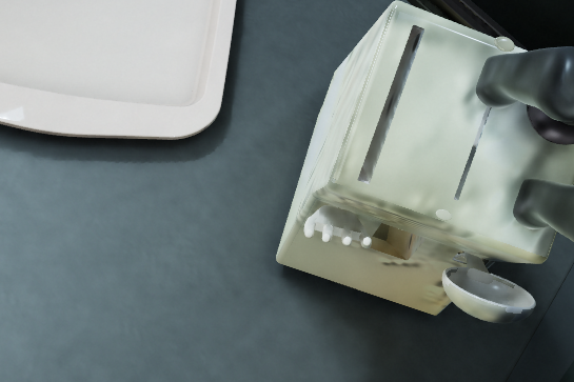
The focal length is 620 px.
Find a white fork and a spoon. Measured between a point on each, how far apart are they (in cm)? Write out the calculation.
White fork: at (354, 230), depth ≈ 20.9 cm
Spoon: at (500, 299), depth ≈ 21.0 cm
Offset in the image plane ≈ 5.5 cm
Depth offset = 21.0 - 20.9 = 0.1 cm
Total distance = sqrt(offset in the image plane^2 + depth offset^2) = sqrt(5.5^2 + 0.1^2) = 5.5 cm
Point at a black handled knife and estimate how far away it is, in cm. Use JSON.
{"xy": [566, 96], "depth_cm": 13.8}
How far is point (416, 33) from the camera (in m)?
0.197
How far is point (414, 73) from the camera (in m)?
0.189
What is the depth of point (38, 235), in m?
0.257
